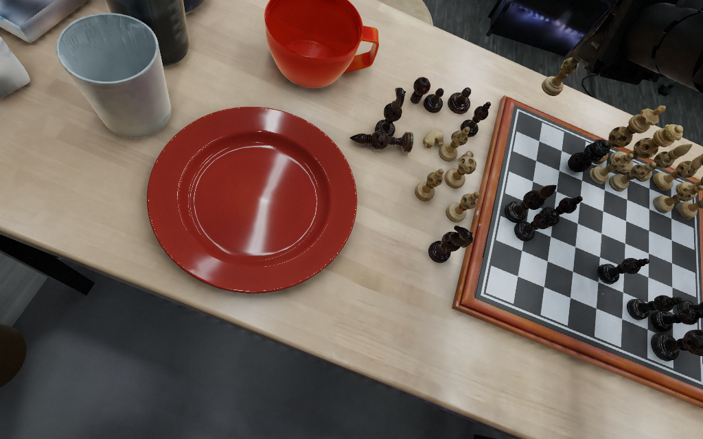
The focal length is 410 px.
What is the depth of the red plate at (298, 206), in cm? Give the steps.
Real size ≈ 25.5 cm
Edges: (146, 199), (356, 199)
Apparent size = 356 − 146 = 210 px
Depth = focal length × real size ÷ apparent size = 410 × 25.5 ÷ 210 = 49.8 cm
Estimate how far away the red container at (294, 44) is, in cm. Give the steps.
Real size ≈ 16.2 cm
Edges: (267, 44), (378, 44)
Apparent size = 378 − 267 = 111 px
Depth = focal length × real size ÷ apparent size = 410 × 16.2 ÷ 111 = 59.8 cm
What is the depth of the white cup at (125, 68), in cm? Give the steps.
Real size ≈ 9.9 cm
Edges: (85, 97), (158, 45)
Apparent size = √((158 − 85)² + (97 − 45)²) = 90 px
Depth = focal length × real size ÷ apparent size = 410 × 9.9 ÷ 90 = 45.1 cm
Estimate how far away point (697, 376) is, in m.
0.551
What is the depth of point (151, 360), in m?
1.312
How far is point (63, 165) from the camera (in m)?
0.501
